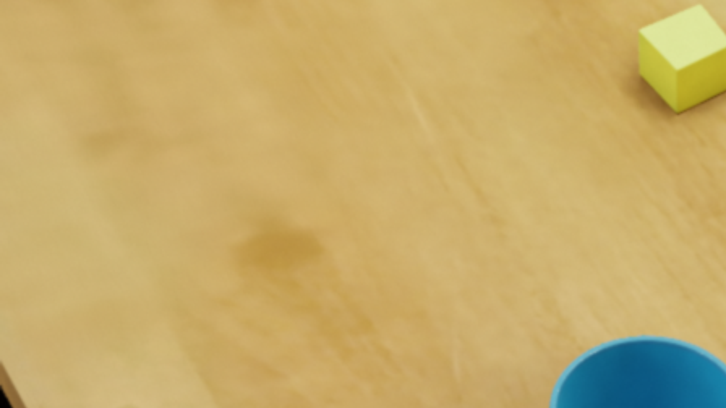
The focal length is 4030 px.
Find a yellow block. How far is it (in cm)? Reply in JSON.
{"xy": [673, 47], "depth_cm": 179.1}
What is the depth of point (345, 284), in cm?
171.9
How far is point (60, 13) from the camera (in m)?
1.836
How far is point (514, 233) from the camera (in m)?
1.743
